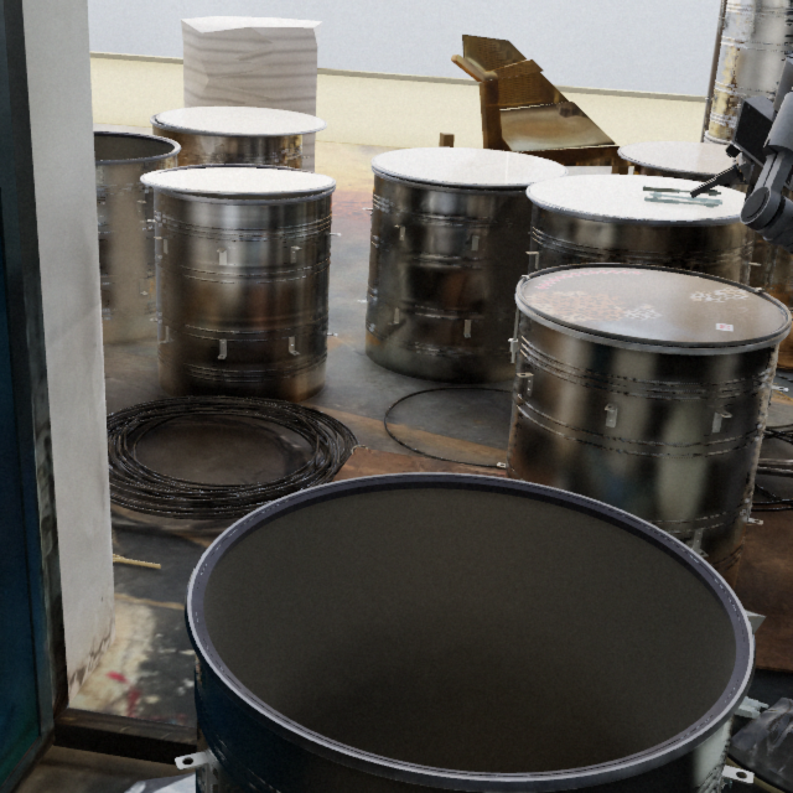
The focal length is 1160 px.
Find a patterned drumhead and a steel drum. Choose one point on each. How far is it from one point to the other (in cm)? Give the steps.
Patterned drumhead: pixel (696, 316), depth ≈ 172.2 cm
Steel drum: pixel (218, 289), depth ≈ 239.7 cm
Difference across the image ≈ 82.3 cm
Depth difference = 239.7 - 172.2 = 67.5 cm
Total distance = √(difference across the image² + depth difference²) = √(82.3² + 67.5²) = 106.4 cm
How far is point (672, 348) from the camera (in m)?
1.59
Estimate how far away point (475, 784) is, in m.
0.74
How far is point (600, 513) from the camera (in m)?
1.11
